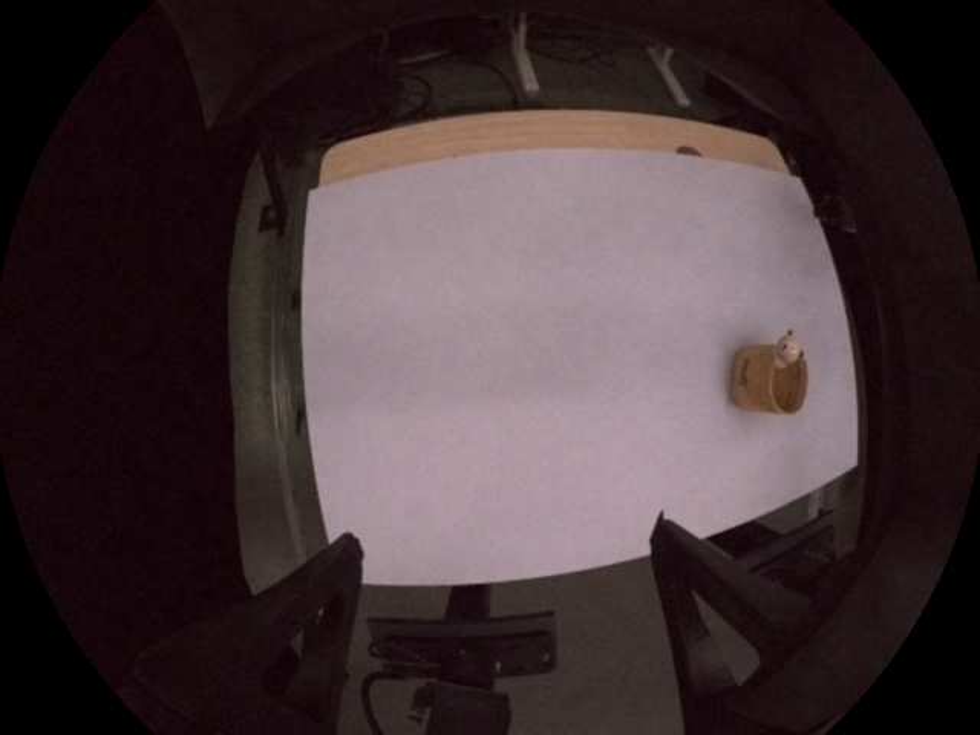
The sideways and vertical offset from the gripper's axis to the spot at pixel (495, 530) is 0.1 inches left and 7.8 inches down.
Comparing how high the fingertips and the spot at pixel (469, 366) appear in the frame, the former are lower.
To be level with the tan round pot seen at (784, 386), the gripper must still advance 8.1 inches.
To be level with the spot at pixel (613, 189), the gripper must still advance 13.9 inches.
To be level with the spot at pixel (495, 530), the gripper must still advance 7.1 inches.
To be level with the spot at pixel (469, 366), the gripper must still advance 10.1 inches.
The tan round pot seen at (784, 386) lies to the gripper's right.
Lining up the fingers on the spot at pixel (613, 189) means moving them 5.4 inches right and 6.1 inches up.
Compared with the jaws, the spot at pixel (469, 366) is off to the left.
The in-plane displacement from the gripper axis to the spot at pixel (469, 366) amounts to 1.2 inches left and 1.7 inches down.
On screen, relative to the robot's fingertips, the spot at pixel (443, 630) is lower.
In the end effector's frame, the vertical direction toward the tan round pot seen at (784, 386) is down.
